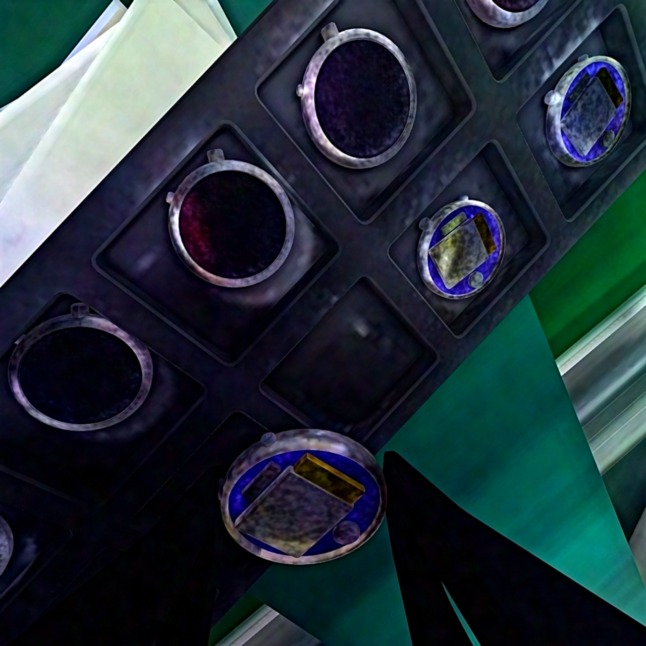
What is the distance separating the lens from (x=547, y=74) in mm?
160

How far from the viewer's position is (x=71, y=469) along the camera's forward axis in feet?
0.519

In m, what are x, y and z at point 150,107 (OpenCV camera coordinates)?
(-0.108, -0.135, 0.246)

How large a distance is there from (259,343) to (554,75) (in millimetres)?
176

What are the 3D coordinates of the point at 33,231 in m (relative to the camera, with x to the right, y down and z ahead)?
(-0.181, -0.057, 0.246)

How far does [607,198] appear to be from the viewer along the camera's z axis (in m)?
0.192

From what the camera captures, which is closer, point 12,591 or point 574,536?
point 12,591

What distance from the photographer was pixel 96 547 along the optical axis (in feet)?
0.522

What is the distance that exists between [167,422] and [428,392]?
11.9cm

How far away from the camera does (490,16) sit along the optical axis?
0.496 feet

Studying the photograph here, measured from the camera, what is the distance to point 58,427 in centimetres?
14.4

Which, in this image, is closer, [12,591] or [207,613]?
[207,613]

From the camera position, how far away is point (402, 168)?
0.542 feet

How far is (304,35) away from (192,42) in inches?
6.25

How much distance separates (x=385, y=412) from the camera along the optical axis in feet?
0.622

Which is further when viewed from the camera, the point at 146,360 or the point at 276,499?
the point at 146,360

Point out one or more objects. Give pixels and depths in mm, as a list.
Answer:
- small round disc (326, 501): 103 mm

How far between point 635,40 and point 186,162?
0.644 ft
